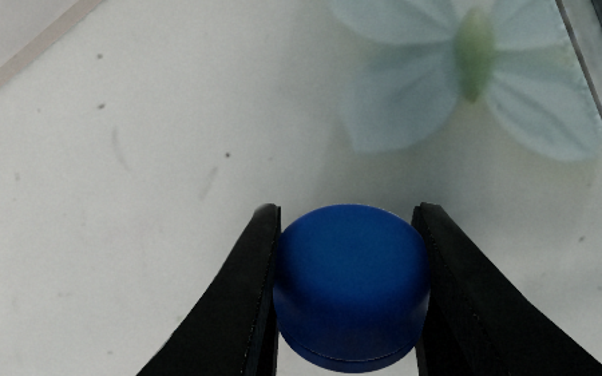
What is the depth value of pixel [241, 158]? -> 14.6 cm
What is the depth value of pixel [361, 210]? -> 8.6 cm
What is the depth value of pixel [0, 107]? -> 15.4 cm
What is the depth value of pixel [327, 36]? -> 14.7 cm
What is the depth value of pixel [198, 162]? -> 14.7 cm
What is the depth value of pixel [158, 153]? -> 14.9 cm
